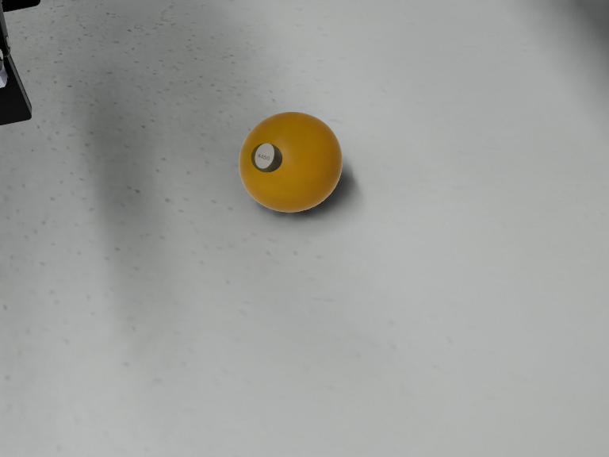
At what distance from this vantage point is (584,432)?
634 millimetres

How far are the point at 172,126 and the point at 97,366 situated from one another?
0.674ft

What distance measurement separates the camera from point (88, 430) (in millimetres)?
633

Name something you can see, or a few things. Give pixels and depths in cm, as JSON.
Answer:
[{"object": "orange fruit", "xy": [280, 168], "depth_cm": 71.5}]

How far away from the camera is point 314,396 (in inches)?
25.59

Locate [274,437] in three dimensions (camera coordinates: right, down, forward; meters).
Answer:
(-0.015, 0.103, 0.630)

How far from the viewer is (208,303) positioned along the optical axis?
2.291 ft

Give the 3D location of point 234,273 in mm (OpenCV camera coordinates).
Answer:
(-39, 25, 716)

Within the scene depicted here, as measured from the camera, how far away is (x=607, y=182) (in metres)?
0.776

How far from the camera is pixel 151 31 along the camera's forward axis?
0.895 meters

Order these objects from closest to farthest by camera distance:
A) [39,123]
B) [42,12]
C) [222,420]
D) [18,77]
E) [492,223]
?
[18,77] → [222,420] → [492,223] → [39,123] → [42,12]

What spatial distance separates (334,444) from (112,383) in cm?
12.0

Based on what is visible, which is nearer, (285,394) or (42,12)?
(285,394)

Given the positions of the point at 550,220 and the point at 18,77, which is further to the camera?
the point at 550,220

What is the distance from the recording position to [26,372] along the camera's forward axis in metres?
0.660

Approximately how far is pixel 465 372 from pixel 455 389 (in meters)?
0.013

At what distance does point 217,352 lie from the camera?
67.2 centimetres

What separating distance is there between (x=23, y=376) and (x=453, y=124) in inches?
12.67
